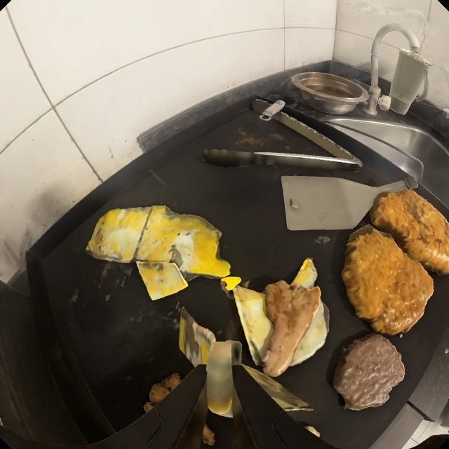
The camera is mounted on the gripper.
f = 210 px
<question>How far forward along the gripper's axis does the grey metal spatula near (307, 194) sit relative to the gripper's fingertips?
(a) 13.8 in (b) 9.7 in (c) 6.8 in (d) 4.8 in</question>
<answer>b</answer>
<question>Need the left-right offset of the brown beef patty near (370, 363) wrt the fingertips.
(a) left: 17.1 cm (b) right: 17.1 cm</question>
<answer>b</answer>
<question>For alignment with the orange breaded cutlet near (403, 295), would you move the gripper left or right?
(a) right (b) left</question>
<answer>a</answer>
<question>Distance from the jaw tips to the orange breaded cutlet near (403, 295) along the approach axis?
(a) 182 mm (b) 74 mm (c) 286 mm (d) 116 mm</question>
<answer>d</answer>
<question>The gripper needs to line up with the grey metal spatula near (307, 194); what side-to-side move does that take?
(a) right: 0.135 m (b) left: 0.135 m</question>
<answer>a</answer>
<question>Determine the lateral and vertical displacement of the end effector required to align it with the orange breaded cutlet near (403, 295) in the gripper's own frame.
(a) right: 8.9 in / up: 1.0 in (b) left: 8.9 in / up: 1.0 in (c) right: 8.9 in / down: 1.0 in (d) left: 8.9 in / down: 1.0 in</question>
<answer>c</answer>
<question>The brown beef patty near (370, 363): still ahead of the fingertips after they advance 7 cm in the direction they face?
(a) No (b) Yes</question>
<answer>b</answer>
